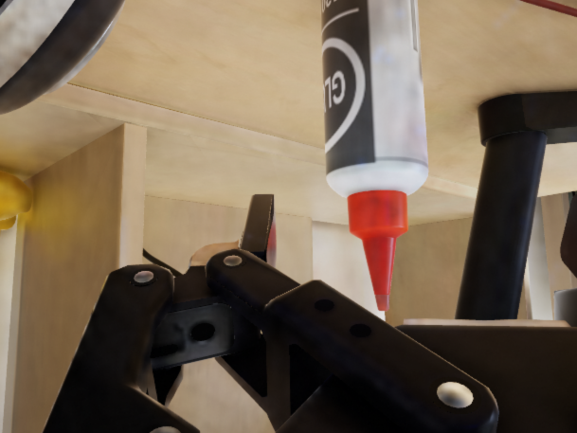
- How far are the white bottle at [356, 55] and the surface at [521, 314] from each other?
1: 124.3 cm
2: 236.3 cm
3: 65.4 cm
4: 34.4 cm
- 3
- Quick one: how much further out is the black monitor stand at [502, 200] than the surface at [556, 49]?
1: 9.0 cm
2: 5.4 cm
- 2
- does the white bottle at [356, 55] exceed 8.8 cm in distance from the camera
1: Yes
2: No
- 1
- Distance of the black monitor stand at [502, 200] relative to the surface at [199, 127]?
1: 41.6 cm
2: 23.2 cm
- 2
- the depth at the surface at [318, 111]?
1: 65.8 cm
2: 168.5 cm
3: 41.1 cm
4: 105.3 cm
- 3
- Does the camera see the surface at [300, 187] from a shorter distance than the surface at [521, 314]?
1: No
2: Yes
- 2
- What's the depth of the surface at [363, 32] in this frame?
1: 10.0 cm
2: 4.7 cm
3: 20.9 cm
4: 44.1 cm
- 3
